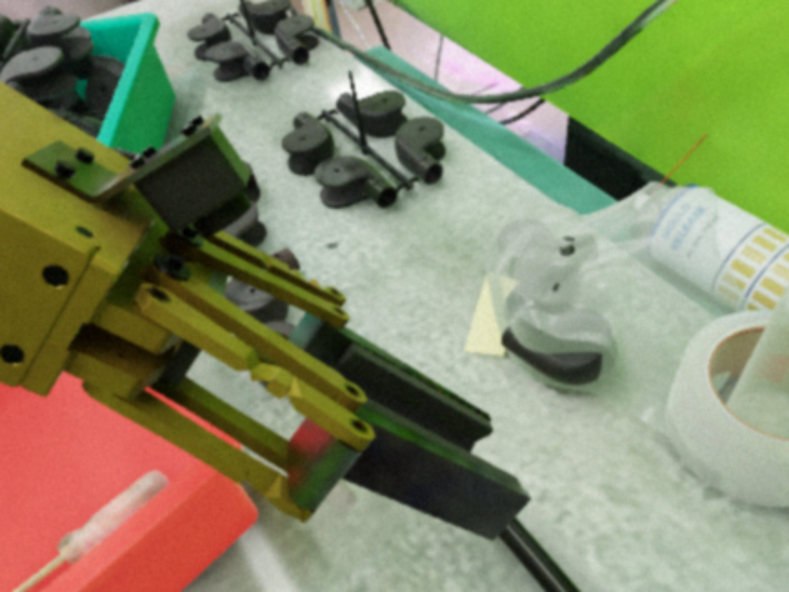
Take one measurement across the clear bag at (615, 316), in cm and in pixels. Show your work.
Actual size: about 16.0 cm
Opposite edges: (502, 336), (743, 294)
Size in the image = sqrt((743 - 502)^2 + (336 - 294)^2) = 245 px
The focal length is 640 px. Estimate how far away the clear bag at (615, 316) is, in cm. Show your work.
Depth = focal length * actual size / size in the image = 640 * 16.0 / 245 = 41.8 cm
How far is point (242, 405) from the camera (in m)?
0.437
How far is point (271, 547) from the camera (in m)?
0.374
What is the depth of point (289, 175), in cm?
59.2
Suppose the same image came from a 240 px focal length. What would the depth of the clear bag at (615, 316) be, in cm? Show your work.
Depth = focal length * actual size / size in the image = 240 * 16.0 / 245 = 15.7 cm
